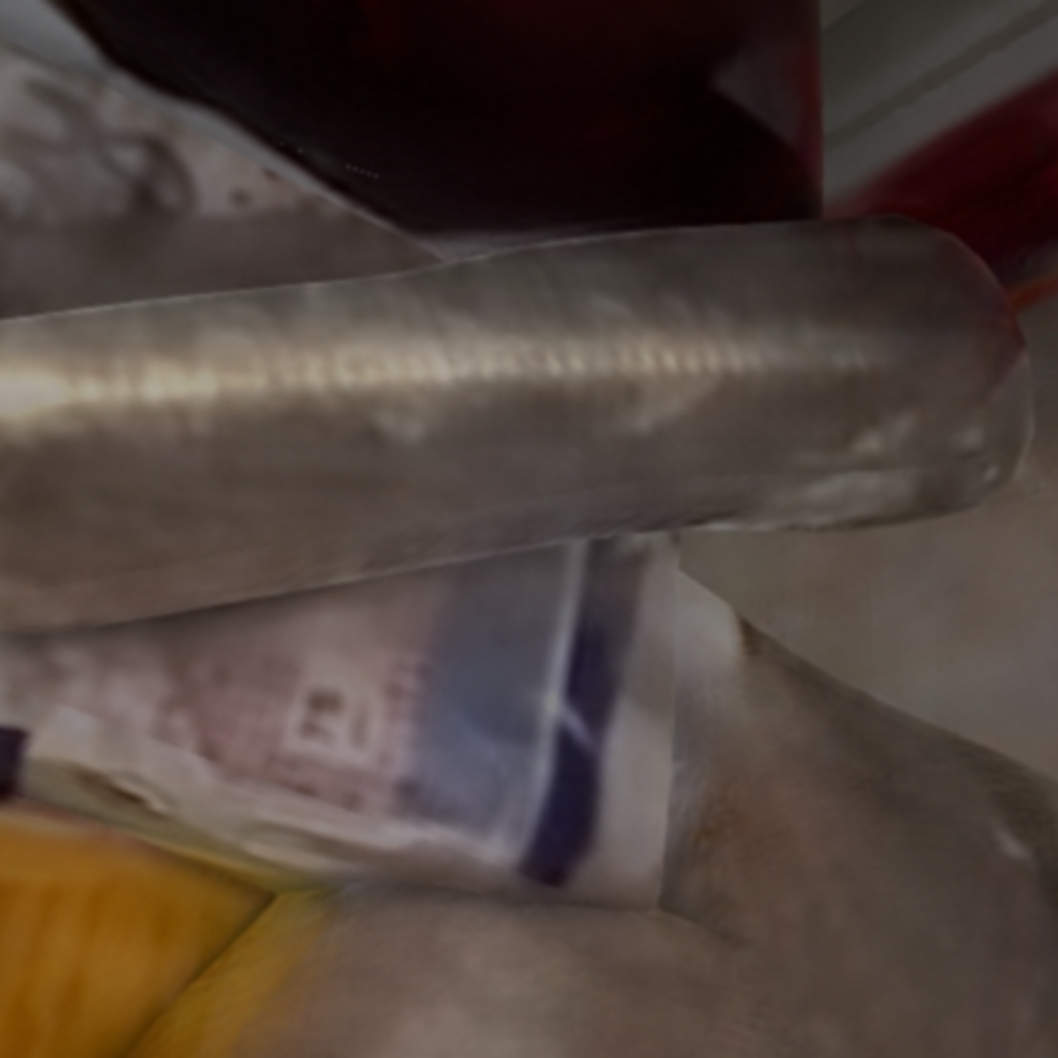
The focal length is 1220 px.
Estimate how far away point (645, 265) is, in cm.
35.0
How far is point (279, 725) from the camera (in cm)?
32.6
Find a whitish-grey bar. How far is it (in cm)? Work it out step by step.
Pixel: (518, 378)
Endpoints: (211, 294), (251, 597)
Span in pixels = sqrt((251 - 211)^2 + (597 - 294)^2) = 306 px
Actual span ≈ 7.6 cm
Depth = focal length * actual span / span in pixels = 1220 * 7.6 / 306 = 30.3 cm
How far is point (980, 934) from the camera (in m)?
0.316
